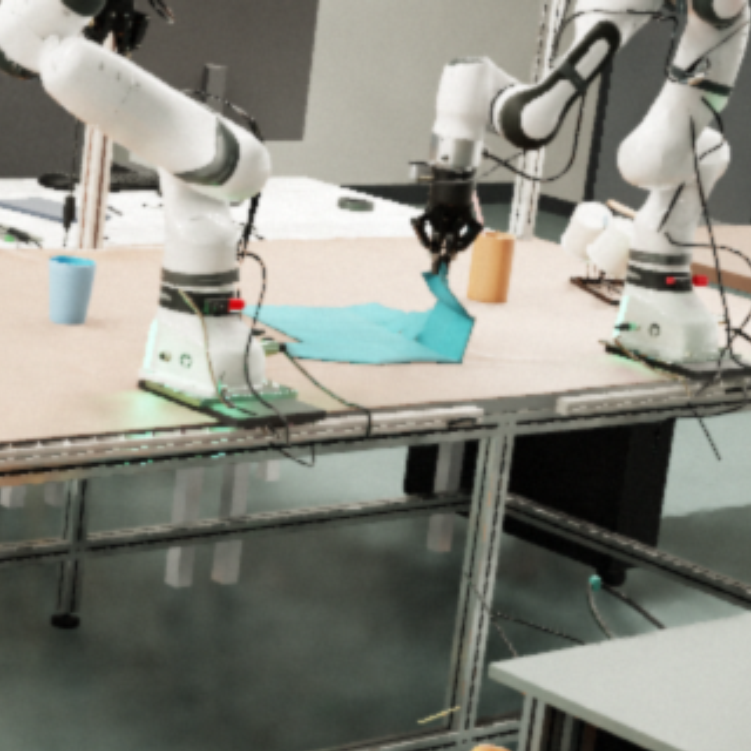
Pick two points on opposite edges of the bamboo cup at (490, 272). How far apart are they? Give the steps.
Actual span ≈ 13.5 cm
Edge pixels: (486, 302), (496, 232)
Span in the image = √((496 - 486)² + (302 - 232)²) = 71 px
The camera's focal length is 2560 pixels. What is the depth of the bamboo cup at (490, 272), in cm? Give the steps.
Distance from the camera = focal length × actual span / span in the image = 2560 × 13.5 / 71 = 486.8 cm
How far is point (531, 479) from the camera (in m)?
5.860
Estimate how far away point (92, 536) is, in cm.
511.5
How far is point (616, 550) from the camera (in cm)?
554.6
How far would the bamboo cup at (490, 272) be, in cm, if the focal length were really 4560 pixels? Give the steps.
Distance from the camera = focal length × actual span / span in the image = 4560 × 13.5 / 71 = 867.0 cm
